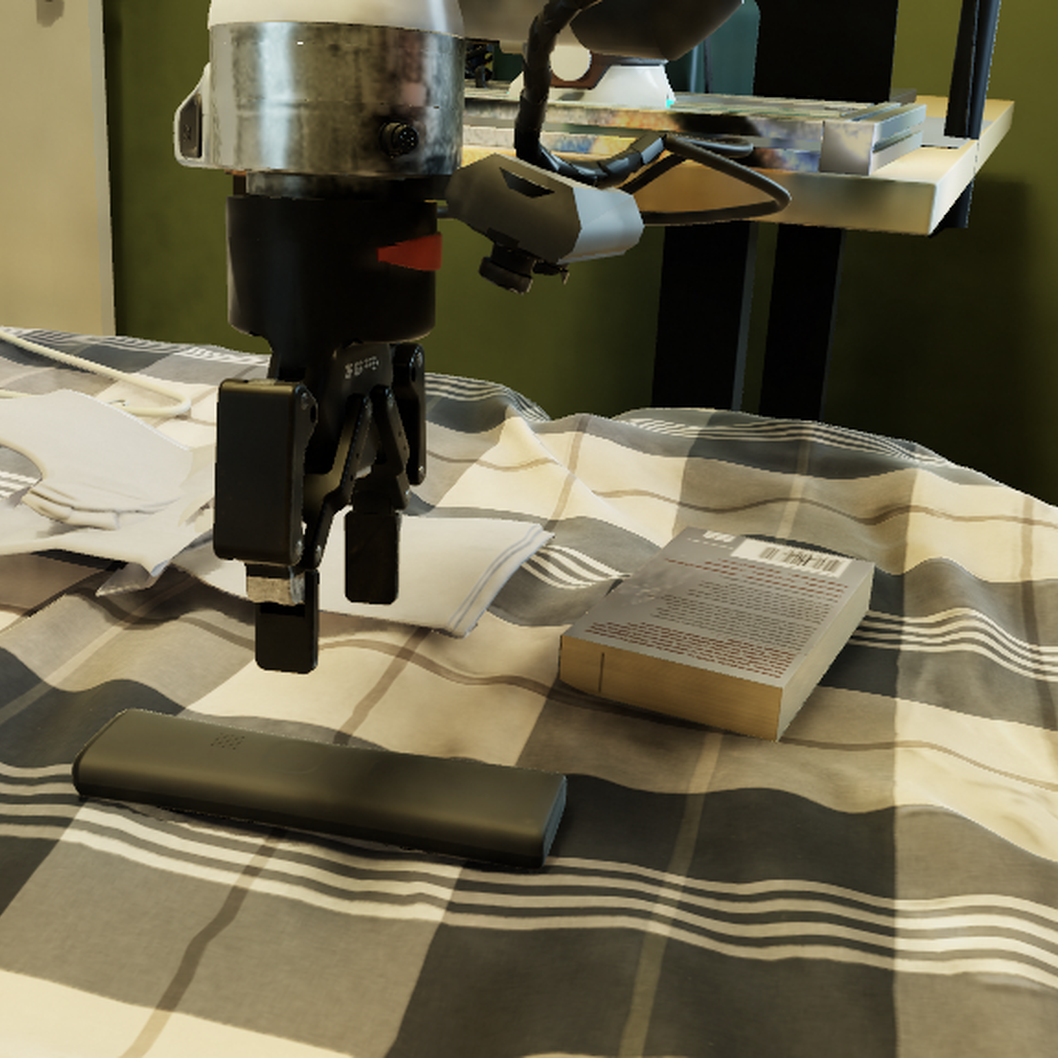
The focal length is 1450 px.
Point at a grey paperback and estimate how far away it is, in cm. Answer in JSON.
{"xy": [654, 651], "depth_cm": 65.2}
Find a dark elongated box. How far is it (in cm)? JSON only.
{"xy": [366, 777], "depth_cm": 54.8}
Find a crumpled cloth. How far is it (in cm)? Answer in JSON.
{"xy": [120, 483], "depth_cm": 78.0}
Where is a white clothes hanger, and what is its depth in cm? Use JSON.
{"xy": [169, 393], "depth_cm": 106.3}
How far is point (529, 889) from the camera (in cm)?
51.5
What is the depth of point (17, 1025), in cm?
46.3
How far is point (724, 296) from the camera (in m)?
1.524
